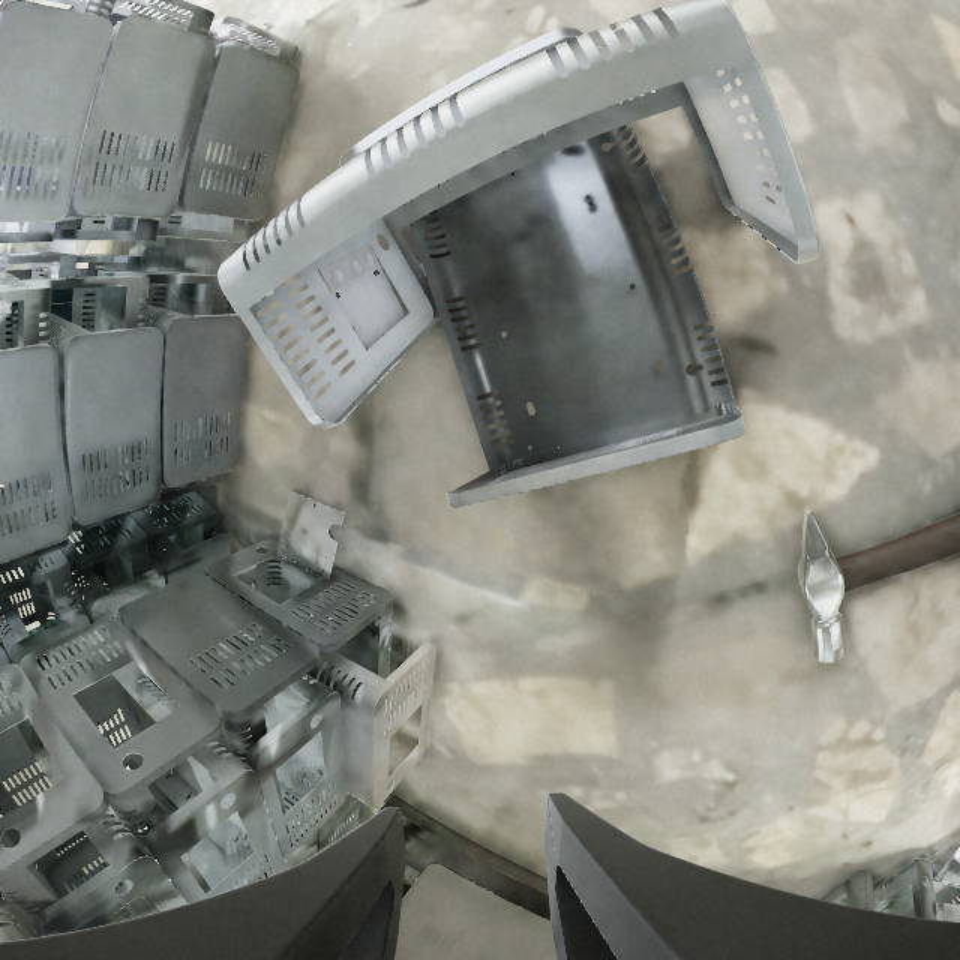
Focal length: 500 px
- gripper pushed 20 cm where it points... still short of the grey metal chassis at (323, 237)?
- no
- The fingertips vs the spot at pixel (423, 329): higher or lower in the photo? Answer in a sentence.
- In the photo, the fingertips appear lower than the spot at pixel (423, 329).
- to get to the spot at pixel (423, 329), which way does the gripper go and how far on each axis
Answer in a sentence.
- You'd move 4.3 cm left, 18.4 cm up and 30.0 cm forward.
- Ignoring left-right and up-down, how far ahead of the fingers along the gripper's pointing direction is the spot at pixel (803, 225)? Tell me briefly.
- 5.5 cm in the pointing direction.
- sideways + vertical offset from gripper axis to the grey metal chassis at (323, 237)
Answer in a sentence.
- Adjust 6.6 cm left and 16.9 cm up.
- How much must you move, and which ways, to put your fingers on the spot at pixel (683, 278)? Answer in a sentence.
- That's 14.2 cm right, 20.5 cm up and 22.8 cm forward.
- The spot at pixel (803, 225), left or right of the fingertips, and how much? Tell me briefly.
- 11.5 cm right or so.
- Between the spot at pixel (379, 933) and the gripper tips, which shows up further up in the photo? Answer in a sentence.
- In the photo, the gripper tips appear further up.
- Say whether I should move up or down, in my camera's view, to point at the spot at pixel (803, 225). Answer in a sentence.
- Camera frame says up.
